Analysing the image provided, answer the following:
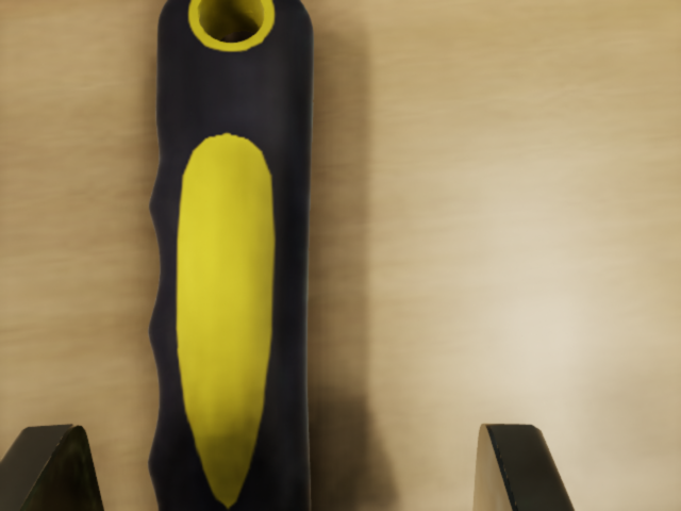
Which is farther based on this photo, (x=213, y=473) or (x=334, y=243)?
(x=334, y=243)

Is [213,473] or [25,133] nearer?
[213,473]

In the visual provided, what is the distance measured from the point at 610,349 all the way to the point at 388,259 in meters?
0.044

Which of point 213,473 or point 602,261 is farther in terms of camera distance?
point 602,261

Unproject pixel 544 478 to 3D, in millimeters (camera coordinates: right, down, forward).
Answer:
(21, 23, 65)

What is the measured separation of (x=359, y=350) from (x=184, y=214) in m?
0.040

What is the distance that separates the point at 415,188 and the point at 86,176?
6.2cm

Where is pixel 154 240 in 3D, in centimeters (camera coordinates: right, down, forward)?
(-3.4, -0.3, 11.6)

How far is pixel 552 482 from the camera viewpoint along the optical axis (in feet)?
0.212

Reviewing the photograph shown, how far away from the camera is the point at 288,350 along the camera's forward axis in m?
0.096

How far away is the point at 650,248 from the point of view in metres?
0.121

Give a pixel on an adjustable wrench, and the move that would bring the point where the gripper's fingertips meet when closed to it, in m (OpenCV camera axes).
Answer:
(215,133), offset (-0.013, -0.047, 0.017)

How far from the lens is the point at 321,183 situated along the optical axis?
120mm

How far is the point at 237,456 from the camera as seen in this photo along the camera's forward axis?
9.2 cm

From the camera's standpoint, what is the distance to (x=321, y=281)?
11.6 centimetres

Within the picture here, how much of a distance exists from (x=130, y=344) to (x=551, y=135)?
0.089 m

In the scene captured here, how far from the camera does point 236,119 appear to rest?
3.95 inches

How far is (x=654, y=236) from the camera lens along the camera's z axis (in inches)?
4.80
